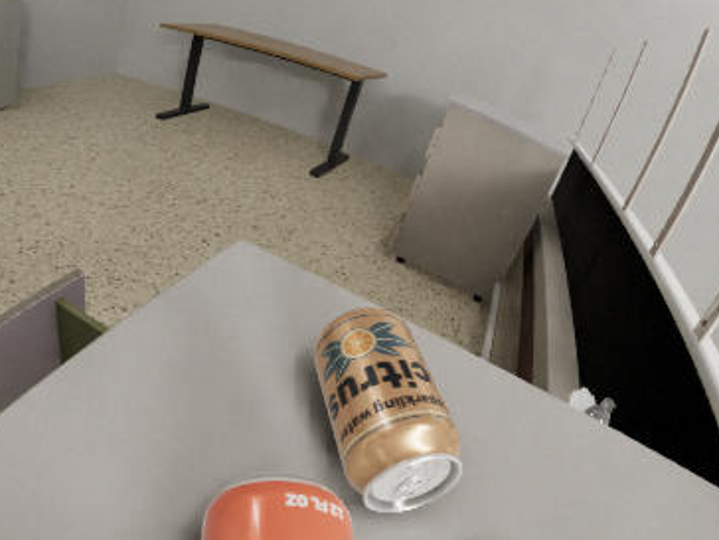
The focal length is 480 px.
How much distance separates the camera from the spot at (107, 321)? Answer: 1.439 metres.
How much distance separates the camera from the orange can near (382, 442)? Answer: 0.220 metres.
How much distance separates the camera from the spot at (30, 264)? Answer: 1.526 metres.
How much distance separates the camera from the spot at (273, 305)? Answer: 0.370 metres.
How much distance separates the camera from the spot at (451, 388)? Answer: 0.357 metres.
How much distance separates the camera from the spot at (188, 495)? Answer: 0.212 metres.
